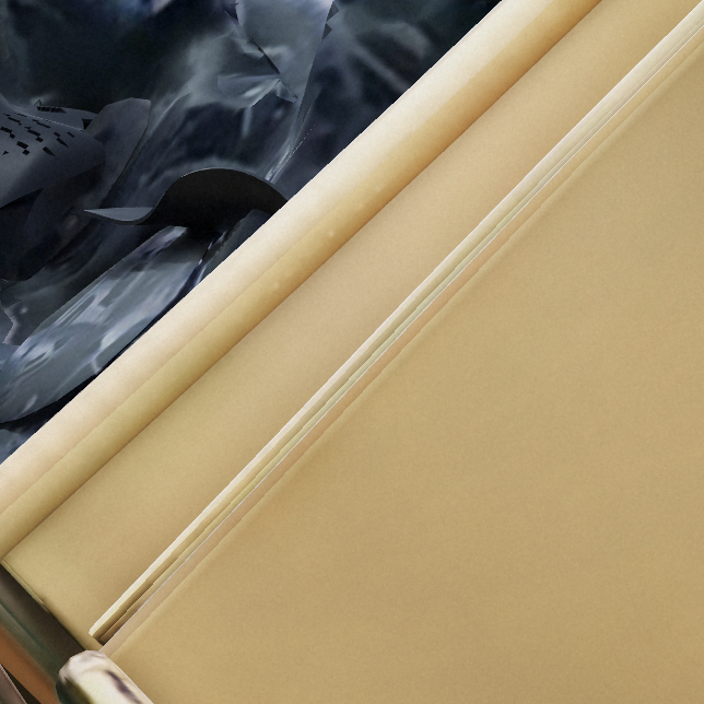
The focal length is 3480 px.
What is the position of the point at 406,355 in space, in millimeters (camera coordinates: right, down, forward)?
(10, 1, 634)

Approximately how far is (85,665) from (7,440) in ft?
0.559

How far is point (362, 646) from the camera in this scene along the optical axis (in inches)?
25.65

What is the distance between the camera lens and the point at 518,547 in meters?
0.660

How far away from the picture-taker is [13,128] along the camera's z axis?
853 millimetres

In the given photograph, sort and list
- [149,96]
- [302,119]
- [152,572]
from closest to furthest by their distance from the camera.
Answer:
1. [152,572]
2. [302,119]
3. [149,96]

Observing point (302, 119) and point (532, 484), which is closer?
point (532, 484)

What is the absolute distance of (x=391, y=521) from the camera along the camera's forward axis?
0.645 m

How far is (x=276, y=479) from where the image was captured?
2.070 feet

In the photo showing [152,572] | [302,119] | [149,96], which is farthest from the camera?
[149,96]

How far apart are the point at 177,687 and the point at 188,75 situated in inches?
11.02

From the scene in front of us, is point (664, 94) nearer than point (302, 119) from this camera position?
Yes

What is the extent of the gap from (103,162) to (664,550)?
24.8cm

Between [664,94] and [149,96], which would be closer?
[664,94]

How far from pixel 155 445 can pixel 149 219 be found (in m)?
0.126

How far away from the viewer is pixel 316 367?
704 mm

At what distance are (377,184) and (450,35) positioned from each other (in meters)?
0.092

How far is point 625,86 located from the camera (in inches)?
25.37

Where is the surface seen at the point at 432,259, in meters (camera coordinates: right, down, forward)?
(0.016, -0.019, 0.708)

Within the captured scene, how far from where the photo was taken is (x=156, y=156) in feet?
2.816

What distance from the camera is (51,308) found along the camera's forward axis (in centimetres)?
85.7

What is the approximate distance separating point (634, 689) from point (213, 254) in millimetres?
171

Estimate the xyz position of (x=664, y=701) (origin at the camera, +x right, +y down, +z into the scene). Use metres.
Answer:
(0.062, 0.069, 0.692)
